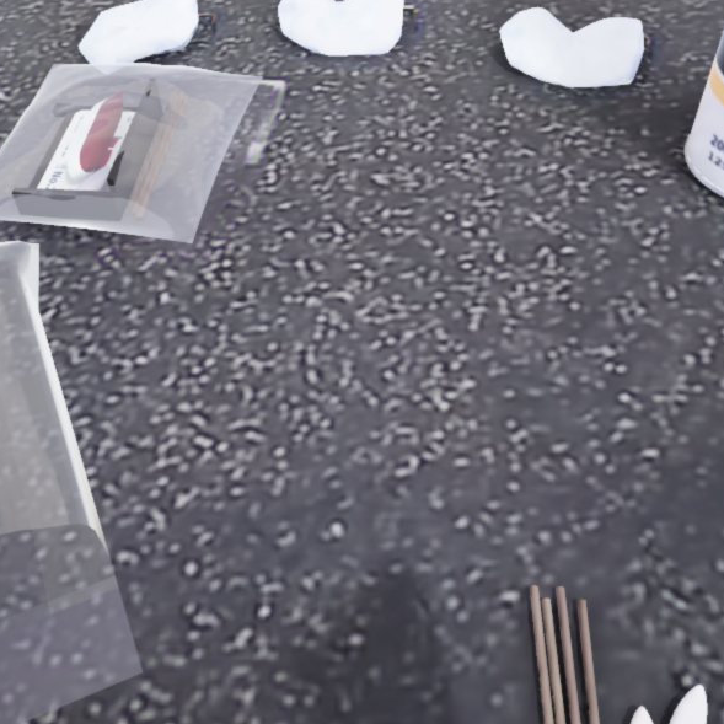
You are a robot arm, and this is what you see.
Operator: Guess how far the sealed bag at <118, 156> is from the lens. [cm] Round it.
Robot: 29
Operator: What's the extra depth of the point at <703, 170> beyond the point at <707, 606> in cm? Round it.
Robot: 9
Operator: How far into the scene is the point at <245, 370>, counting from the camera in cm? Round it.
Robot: 25
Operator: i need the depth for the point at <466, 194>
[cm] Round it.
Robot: 30
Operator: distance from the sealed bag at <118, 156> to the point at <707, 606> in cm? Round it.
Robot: 22
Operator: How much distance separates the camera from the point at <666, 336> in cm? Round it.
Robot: 26
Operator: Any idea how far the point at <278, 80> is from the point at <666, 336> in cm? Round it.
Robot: 18
